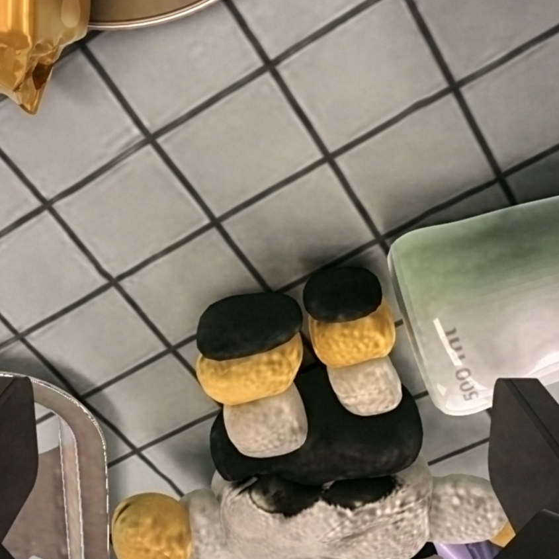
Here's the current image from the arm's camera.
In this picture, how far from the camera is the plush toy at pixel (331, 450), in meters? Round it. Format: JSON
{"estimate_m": 0.27}
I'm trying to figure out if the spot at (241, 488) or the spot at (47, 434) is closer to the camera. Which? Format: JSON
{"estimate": "spot at (241, 488)"}
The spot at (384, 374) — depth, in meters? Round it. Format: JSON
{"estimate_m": 0.27}
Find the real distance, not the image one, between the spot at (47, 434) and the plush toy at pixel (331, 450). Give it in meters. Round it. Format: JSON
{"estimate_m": 0.13}
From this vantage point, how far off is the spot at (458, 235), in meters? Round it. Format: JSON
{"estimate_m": 0.25}
